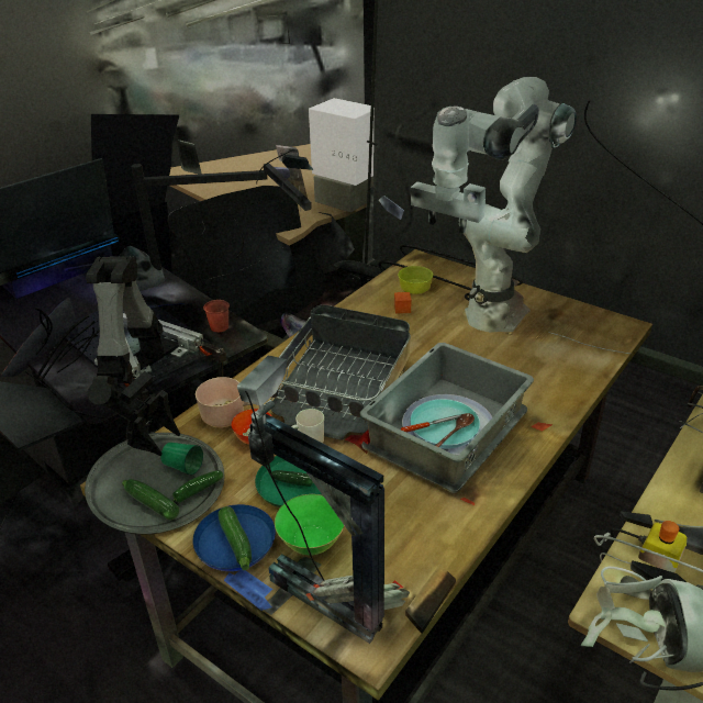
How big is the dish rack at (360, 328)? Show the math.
Actual size ~ 29.6 cm
Edges: (310, 321), (406, 340)
Size in pixels = sqrt((406 - 310)**2 + (340 - 321)**2) = 98 px
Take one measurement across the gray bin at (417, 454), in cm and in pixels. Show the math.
Actual size ~ 30.7 cm
Edges: (403, 374), (492, 451)
Size in pixels = sqrt((492 - 403)**2 + (451 - 374)**2) = 118 px
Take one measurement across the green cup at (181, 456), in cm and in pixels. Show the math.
Actual size ~ 6.5 cm
Edges: (180, 469), (183, 443)
Size in pixels = sqrt((183 - 180)**2 + (469 - 443)**2) = 26 px
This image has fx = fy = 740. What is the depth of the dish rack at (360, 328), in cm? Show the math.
Depth = focal length * actual size / size in pixels = 740 * 29.6 / 98 = 223.5 cm
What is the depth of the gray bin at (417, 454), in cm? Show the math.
Depth = focal length * actual size / size in pixels = 740 * 30.7 / 118 = 192.5 cm
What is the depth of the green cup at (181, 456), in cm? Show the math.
Depth = focal length * actual size / size in pixels = 740 * 6.5 / 26 = 185.0 cm
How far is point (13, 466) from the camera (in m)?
2.93
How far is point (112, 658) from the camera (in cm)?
223.8
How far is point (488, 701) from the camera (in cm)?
210.5
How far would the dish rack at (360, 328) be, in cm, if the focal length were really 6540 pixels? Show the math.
Depth = focal length * actual size / size in pixels = 6540 * 29.6 / 98 = 1975.3 cm
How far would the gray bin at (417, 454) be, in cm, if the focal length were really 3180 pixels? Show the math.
Depth = focal length * actual size / size in pixels = 3180 * 30.7 / 118 = 827.3 cm
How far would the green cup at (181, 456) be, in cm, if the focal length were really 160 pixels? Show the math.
Depth = focal length * actual size / size in pixels = 160 * 6.5 / 26 = 40.0 cm
